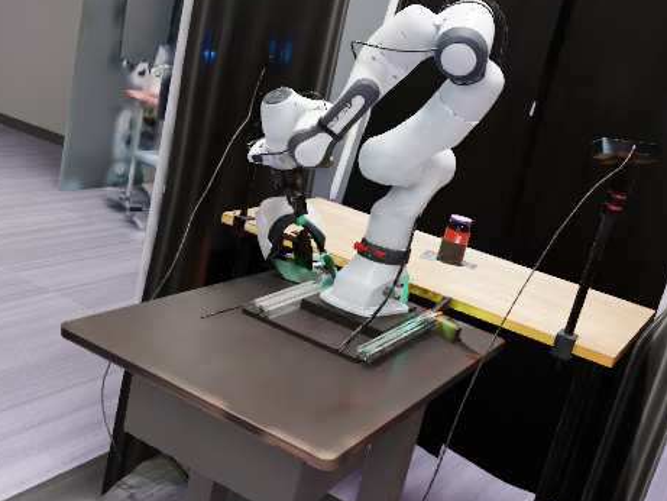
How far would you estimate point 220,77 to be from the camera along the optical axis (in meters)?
2.499

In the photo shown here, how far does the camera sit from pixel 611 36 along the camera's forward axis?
113.39 inches

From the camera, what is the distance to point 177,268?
8.510 feet

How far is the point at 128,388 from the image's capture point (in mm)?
2517

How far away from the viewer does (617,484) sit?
101.34 inches

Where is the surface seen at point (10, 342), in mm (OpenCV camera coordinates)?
(-1288, 367, 3424)

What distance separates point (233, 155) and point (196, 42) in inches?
18.91

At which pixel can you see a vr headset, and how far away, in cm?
[277, 213], 215.4 cm

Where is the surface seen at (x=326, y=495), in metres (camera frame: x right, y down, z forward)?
(-0.024, 0.811, 2.876)

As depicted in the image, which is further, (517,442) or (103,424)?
(517,442)

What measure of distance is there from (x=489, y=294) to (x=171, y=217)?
0.918 m

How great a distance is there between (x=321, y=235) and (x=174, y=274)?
0.602m

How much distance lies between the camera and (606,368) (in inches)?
105.42

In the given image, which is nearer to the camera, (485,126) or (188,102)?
(188,102)

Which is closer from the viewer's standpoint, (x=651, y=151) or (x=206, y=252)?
(x=651, y=151)

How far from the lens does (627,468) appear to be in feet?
7.981

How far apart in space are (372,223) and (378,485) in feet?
1.918

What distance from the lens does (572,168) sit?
9.832 feet
